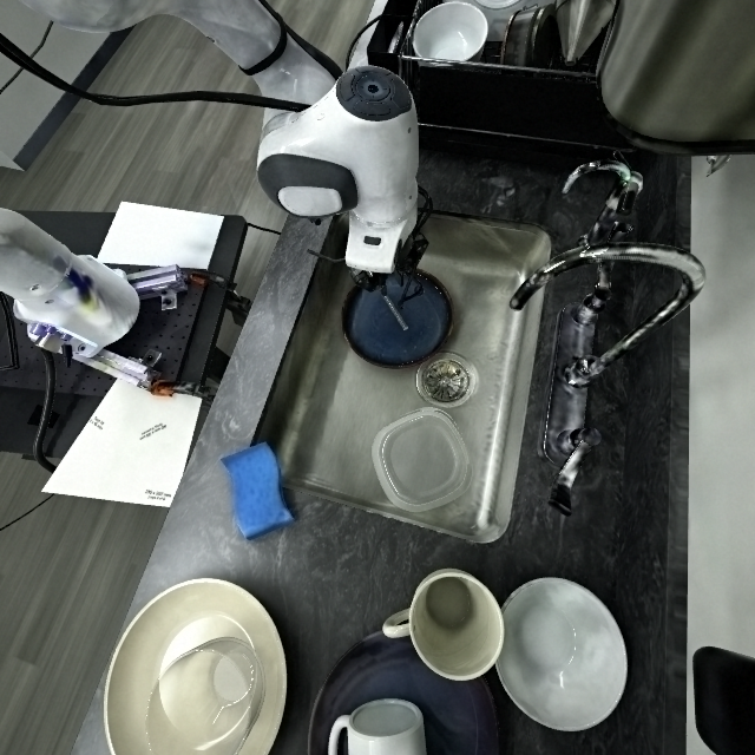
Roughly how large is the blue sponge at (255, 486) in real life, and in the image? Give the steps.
Actual size ≈ 11.9 cm
Edges: (246, 449), (268, 532)
Size in pixels = √((268 − 246)² + (532 − 449)²) = 86 px
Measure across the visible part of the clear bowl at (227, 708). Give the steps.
Actual size ≈ 11.8 cm
Edges: (150, 696), (263, 696)
Size in pixels = 263 − 150 = 113 px
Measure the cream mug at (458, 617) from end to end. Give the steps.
Actual size ≈ 9.3 cm
Edges: (424, 662), (483, 584)
Size in pixels = √((483 − 424)² + (662 − 584)²) = 98 px
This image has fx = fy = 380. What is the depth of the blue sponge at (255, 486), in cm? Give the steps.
Distance from the camera = focal length × actual size ÷ size in pixels = 380 × 11.9 ÷ 86 = 52.6 cm
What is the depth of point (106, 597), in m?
1.316
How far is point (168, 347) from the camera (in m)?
0.764
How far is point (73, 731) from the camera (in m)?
1.197
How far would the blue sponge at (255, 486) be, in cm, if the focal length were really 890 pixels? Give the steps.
Distance from the camera = focal length × actual size ÷ size in pixels = 890 × 11.9 ÷ 86 = 123.2 cm
